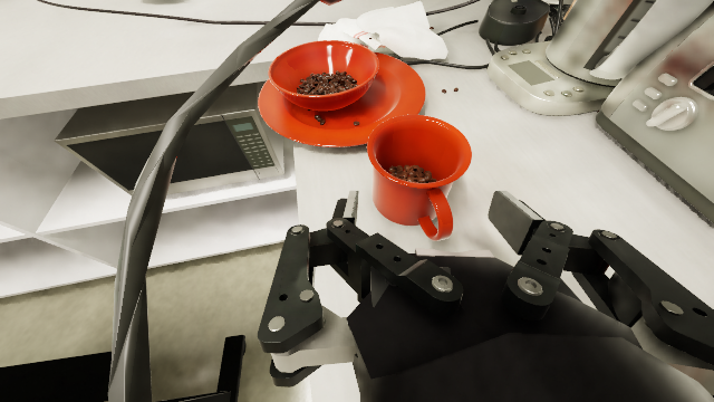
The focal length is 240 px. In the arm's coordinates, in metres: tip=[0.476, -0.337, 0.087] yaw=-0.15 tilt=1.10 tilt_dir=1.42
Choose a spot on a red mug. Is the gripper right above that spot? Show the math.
Red mug: pixel (399, 191)
Where the gripper would land: (404, 243)
Gap right in the picture ~ -0.010 m
Gap up in the picture ~ 0.023 m
Picture right, in the arm's axes = (cos(yaw), sin(yaw)) = (cos(-0.15), sin(-0.15)) = (0.989, -0.149)
Picture up, in the arm's axes = (-sin(yaw), cos(yaw)) = (0.149, 0.989)
Move = gap right * picture right + gap up * picture up = -0.010 * (0.989, -0.149) + 0.023 * (0.149, 0.989) = (-0.006, 0.024) m
Target = tip + move = (0.476, -0.337) + (-0.006, 0.024) = (0.470, -0.313) m
Distance to move = sqrt((-0.006)**2 + 0.024**2) = 0.025 m
Lined up (within 0.02 m)? 0.025 >= 0.02, so no
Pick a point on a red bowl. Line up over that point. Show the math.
Red bowl: pixel (346, 63)
Where the gripper would land: (404, 243)
Gap right in the picture ~ -0.075 m
Gap up in the picture ~ 0.303 m
Picture right, in the arm's axes = (cos(yaw), sin(yaw)) = (cos(-0.15), sin(-0.15)) = (0.989, -0.149)
Picture up, in the arm's axes = (-sin(yaw), cos(yaw)) = (0.149, 0.989)
Move = gap right * picture right + gap up * picture up = -0.075 * (0.989, -0.149) + 0.303 * (0.149, 0.989) = (-0.029, 0.311) m
Target = tip + move = (0.476, -0.337) + (-0.029, 0.311) = (0.447, -0.026) m
Distance to move = sqrt((-0.029)**2 + 0.311**2) = 0.312 m
Lined up already (within 0.02 m)? 0.312 >= 0.02, so no
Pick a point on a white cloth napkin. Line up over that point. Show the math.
White cloth napkin: pixel (377, 36)
Where the gripper would land: (404, 243)
Gap right in the picture ~ -0.024 m
Gap up in the picture ~ 0.391 m
Picture right, in the arm's axes = (cos(yaw), sin(yaw)) = (cos(-0.15), sin(-0.15)) = (0.989, -0.149)
Picture up, in the arm's axes = (-sin(yaw), cos(yaw)) = (0.149, 0.989)
Move = gap right * picture right + gap up * picture up = -0.024 * (0.989, -0.149) + 0.391 * (0.149, 0.989) = (0.035, 0.390) m
Target = tip + move = (0.476, -0.337) + (0.035, 0.390) = (0.511, 0.053) m
Distance to move = sqrt(0.035**2 + 0.390**2) = 0.392 m
Lined up already (within 0.02 m)? 0.392 >= 0.02, so no
